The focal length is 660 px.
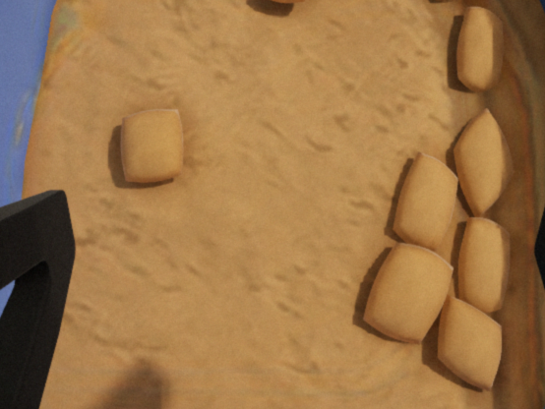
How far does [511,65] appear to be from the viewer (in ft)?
0.912

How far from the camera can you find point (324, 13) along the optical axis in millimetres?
290

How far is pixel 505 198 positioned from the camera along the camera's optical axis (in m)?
0.269

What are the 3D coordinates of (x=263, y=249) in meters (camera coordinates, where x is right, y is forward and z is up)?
(-0.004, 0.265, -0.018)

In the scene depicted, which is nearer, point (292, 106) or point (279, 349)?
point (279, 349)

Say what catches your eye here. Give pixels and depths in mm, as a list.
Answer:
- crumbed dumpling [143, 146]: 255 mm

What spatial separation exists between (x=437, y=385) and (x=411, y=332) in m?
0.023

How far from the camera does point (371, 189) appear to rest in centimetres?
26.7

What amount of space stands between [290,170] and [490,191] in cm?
7.9

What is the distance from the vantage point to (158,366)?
252mm

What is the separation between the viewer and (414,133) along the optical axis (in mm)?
273

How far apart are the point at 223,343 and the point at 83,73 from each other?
0.128m

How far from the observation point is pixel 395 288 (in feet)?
0.822

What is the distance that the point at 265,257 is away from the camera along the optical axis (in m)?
0.265

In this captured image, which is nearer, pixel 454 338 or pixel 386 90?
pixel 454 338

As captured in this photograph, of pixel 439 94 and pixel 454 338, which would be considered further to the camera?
pixel 439 94

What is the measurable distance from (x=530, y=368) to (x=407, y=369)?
0.048 metres

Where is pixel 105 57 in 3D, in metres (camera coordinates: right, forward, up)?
(-0.071, 0.281, 0.063)
